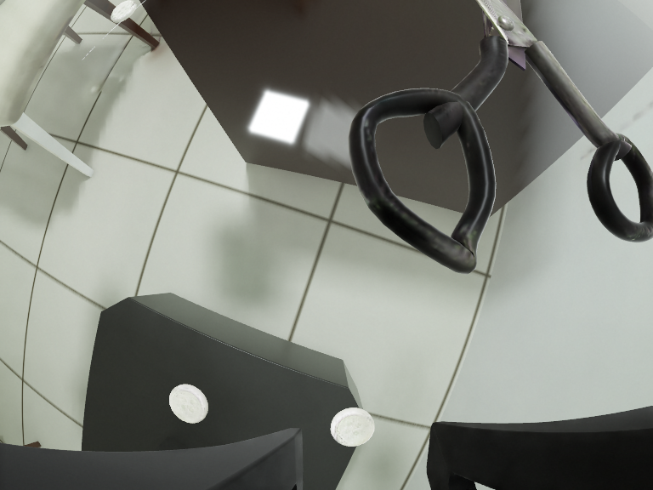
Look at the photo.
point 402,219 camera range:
72 mm
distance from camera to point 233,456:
29 mm
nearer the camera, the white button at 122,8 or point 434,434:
Point 434,434
